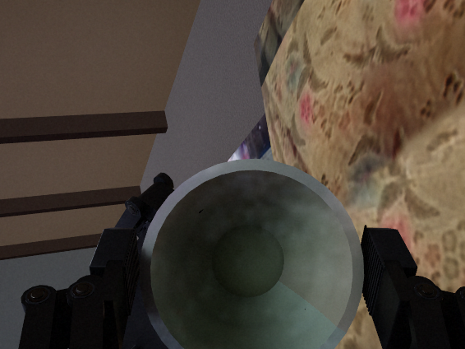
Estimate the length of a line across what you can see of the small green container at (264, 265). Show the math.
True size ≈ 6.0 cm
Opposite edges: (139, 265), (363, 265)
Size in pixels = 363 − 139 = 224 px
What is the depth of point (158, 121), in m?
2.010
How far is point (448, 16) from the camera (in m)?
0.456
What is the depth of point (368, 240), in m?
0.135
